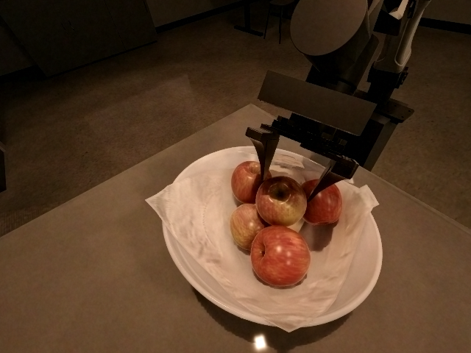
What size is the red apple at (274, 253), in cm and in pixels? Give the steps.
Physical size: about 8.4 cm
Endpoints: (252, 242), (307, 270)
Size in pixels = sqrt((307 - 252)^2 + (270 - 242)^2) = 62 px
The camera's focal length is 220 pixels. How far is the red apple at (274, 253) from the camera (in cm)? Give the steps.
Distance from the camera = focal length * physical size / size in pixels = 220 * 8.4 / 62 = 29.8 cm
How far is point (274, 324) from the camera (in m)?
0.21
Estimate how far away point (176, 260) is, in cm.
25.1
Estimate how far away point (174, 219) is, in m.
0.30
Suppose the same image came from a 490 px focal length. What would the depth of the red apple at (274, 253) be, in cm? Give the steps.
Distance from the camera = focal length * physical size / size in pixels = 490 * 8.4 / 62 = 66.4 cm
